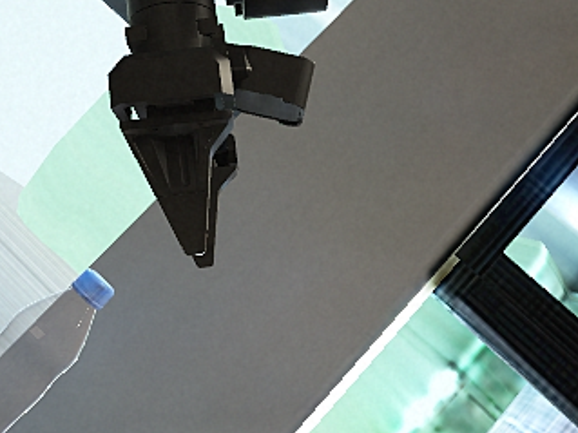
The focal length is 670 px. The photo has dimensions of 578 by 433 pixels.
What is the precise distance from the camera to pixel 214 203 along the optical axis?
0.463m

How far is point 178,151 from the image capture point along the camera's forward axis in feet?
1.185

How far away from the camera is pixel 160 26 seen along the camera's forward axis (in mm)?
402

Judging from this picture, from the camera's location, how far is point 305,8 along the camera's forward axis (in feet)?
1.435

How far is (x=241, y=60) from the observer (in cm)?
40.3

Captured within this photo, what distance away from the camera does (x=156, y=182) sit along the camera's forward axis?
35.6 centimetres
